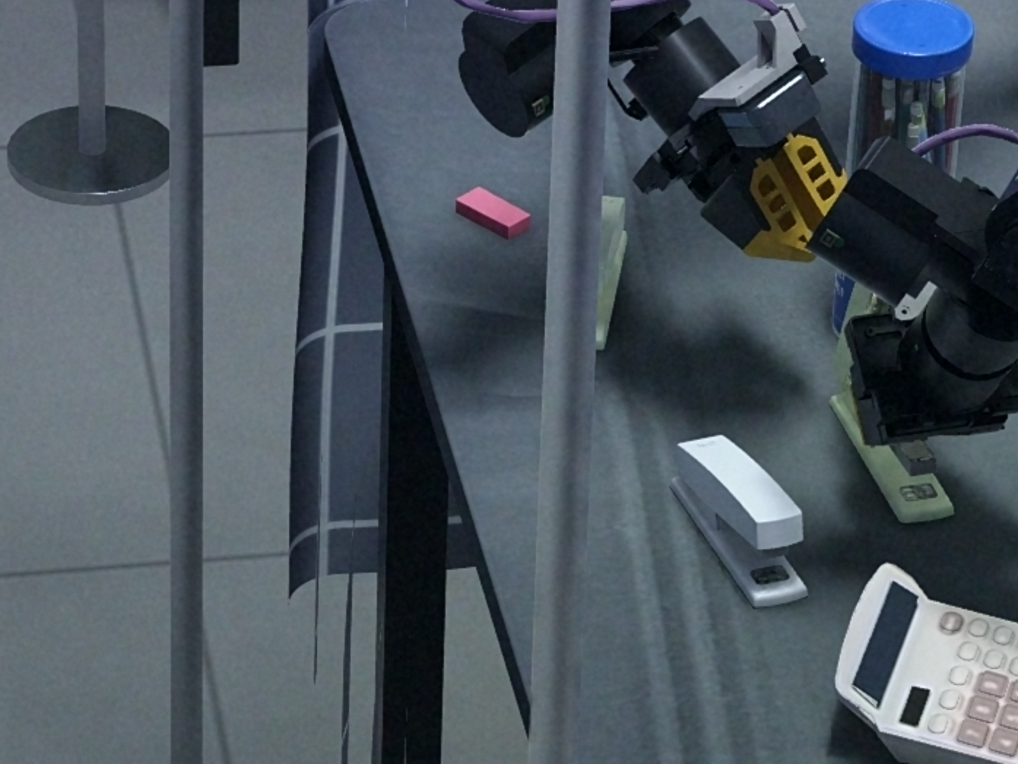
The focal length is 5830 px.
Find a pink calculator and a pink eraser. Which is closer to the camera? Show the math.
Pink calculator: at (947, 696), depth ≈ 302.9 cm
Pink eraser: at (484, 212), depth ≈ 341.5 cm
Compare the depths: 302.9 < 341.5
Closer to the camera: pink calculator
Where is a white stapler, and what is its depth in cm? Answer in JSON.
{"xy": [742, 498], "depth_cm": 312.0}
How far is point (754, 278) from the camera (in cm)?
339.3
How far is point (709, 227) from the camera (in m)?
3.44
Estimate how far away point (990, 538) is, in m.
3.19
